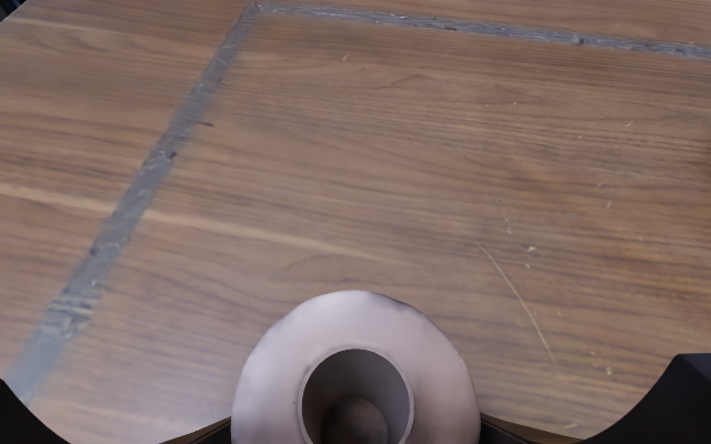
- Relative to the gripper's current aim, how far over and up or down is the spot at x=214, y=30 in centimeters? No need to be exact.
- Left 11 cm, up 13 cm.
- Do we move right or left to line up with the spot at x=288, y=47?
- Left.
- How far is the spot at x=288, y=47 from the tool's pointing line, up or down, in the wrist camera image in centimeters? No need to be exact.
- Up 12 cm.
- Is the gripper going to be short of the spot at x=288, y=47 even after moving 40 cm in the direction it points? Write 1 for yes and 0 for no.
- 0
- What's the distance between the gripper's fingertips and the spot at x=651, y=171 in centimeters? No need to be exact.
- 26 cm.
